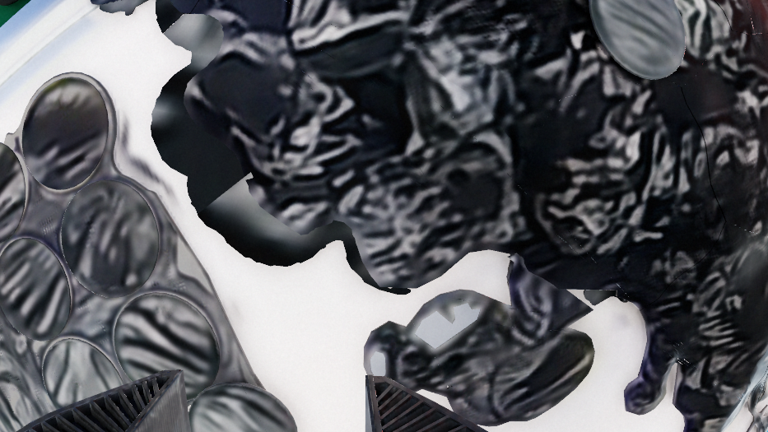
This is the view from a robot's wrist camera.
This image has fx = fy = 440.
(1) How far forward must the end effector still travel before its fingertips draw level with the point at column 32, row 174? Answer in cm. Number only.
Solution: 3
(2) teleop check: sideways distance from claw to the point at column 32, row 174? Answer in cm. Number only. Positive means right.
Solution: -10
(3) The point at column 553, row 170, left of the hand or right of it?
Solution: right
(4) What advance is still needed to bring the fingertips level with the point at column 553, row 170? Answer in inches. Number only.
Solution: 1
